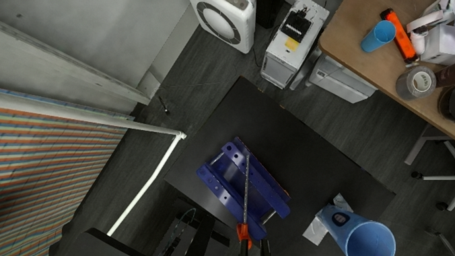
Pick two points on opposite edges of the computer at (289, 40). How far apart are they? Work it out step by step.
Real size: about 21.9 cm
Opposite edges: (276, 33), (308, 51)
Apparent size = sqrt((308 - 276)^2 + (51 - 33)^2) = 37 px
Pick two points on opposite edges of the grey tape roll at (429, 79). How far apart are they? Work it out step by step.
Real size: about 11.3 cm
Opposite edges: (412, 68), (419, 98)
Apparent size = sqrt((419 - 412)^2 + (98 - 68)^2) = 31 px
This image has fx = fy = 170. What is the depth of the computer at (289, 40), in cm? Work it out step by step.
Distance = focal length * real size / apparent size = 170 * 21.9 / 37 = 100.6 cm
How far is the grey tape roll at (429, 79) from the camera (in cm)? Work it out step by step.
Distance = focal length * real size / apparent size = 170 * 11.3 / 31 = 62.0 cm
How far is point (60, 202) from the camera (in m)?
1.07
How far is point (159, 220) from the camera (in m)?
1.38
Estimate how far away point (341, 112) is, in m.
1.41
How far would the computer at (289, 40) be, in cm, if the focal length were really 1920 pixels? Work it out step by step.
Distance = focal length * real size / apparent size = 1920 * 21.9 / 37 = 1136.4 cm
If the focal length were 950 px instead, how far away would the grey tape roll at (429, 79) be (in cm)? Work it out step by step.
Distance = focal length * real size / apparent size = 950 * 11.3 / 31 = 346.3 cm
